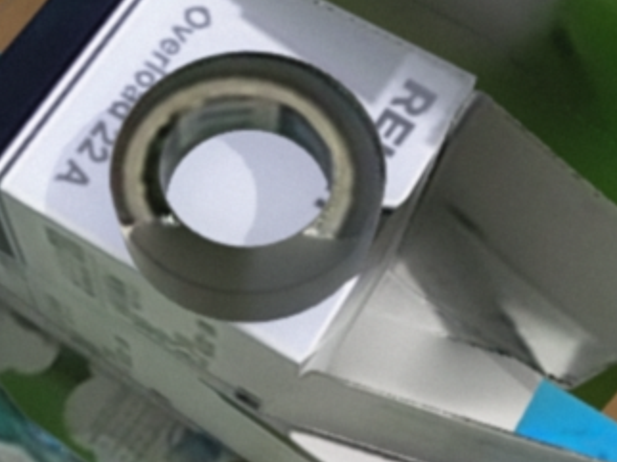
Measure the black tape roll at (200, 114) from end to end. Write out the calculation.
Physical size ≈ 5.4 cm
Edge pixels: (109, 186), (384, 186)
Size in pixels = 384 - 109 = 275 px
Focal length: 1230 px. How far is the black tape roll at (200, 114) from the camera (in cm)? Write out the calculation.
Distance from the camera = focal length * physical size / size in pixels = 1230 * 5.4 / 275 = 24.2 cm
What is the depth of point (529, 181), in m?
0.264
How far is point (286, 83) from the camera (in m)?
0.250
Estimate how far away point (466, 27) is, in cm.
32.2
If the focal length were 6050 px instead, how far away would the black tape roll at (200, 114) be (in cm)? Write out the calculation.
Distance from the camera = focal length * physical size / size in pixels = 6050 * 5.4 / 275 = 118.8 cm
